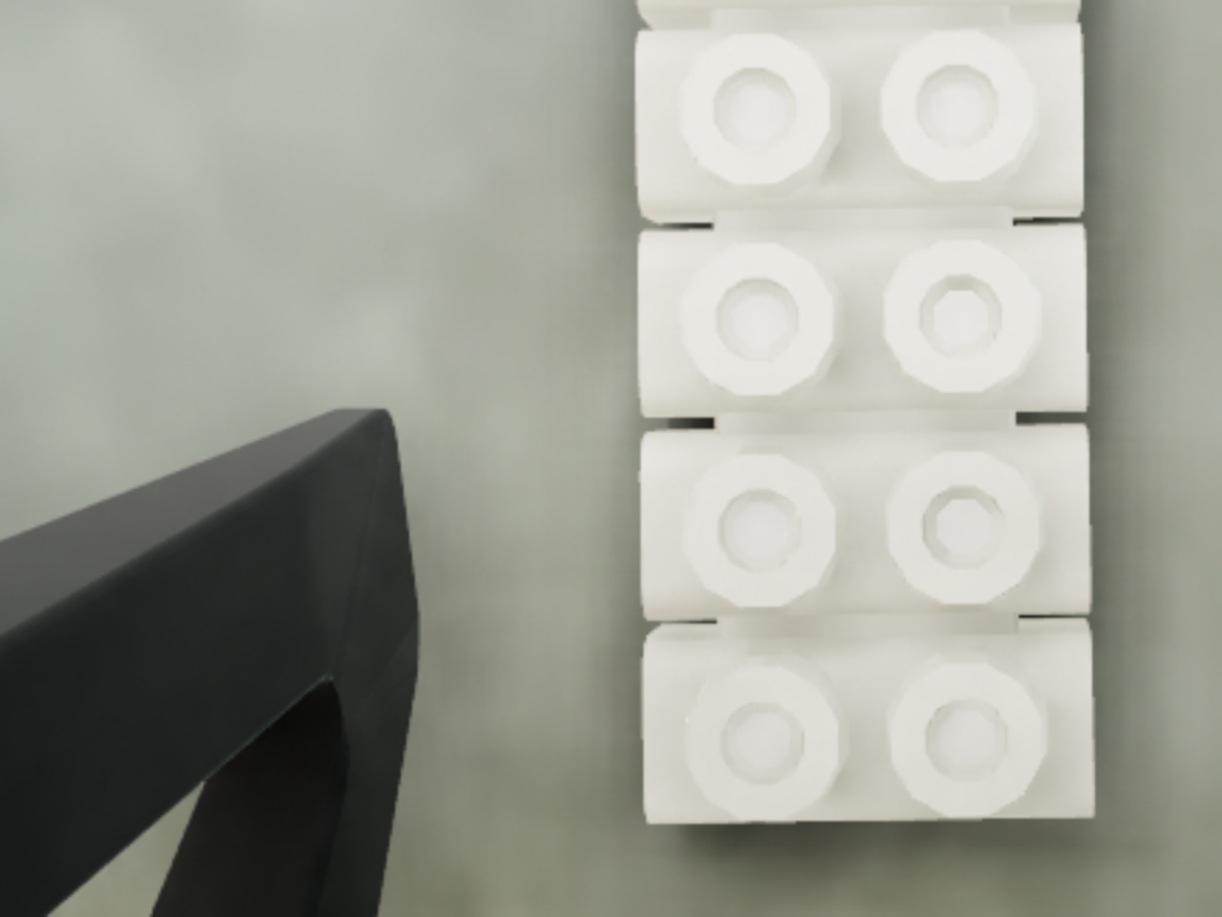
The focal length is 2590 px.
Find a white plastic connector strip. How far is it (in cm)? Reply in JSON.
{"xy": [876, 83], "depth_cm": 13.7}
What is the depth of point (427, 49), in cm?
14.8
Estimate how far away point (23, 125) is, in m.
0.15
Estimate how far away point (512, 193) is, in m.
0.15
